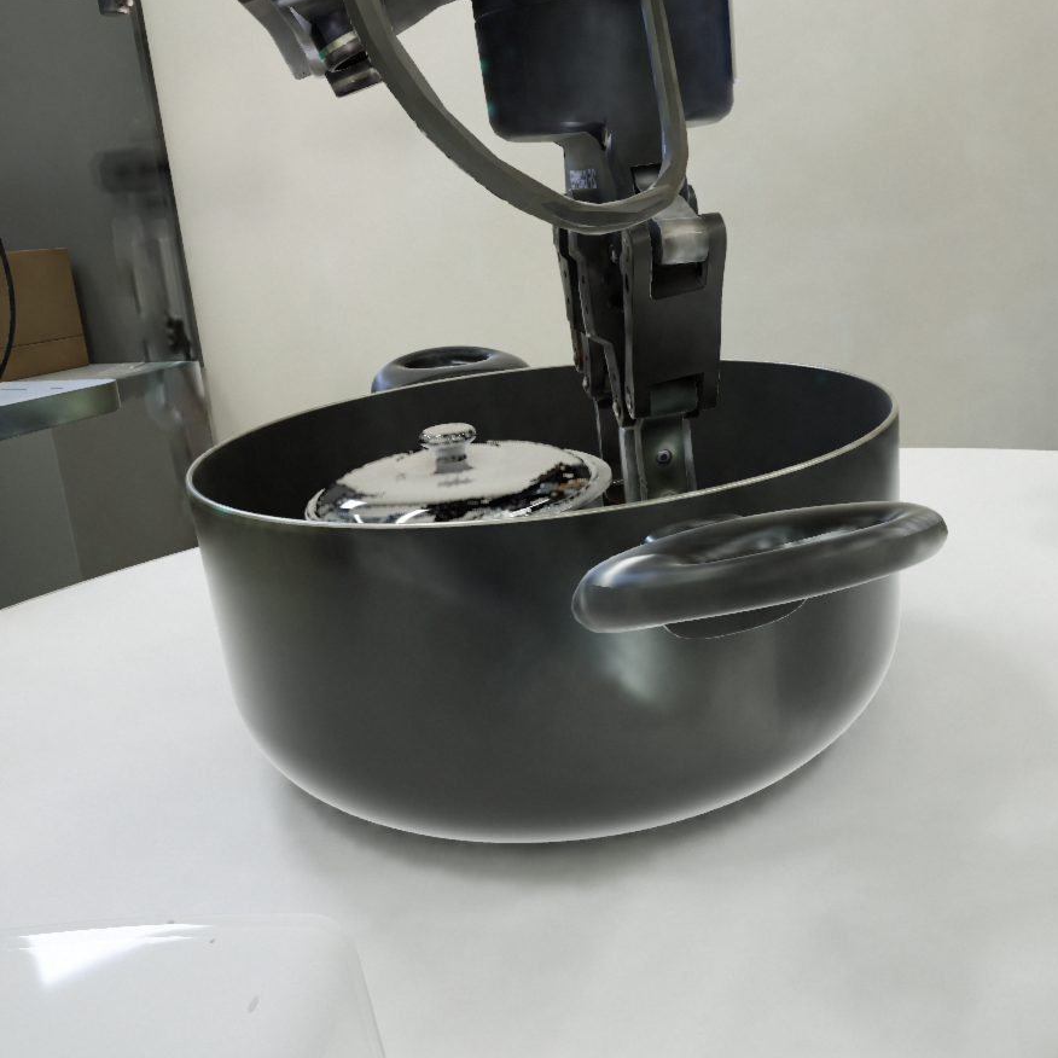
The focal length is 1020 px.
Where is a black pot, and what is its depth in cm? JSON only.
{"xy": [703, 622], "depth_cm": 23.6}
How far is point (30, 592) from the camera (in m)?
1.748
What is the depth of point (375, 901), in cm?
27.9
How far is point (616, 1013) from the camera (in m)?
0.233
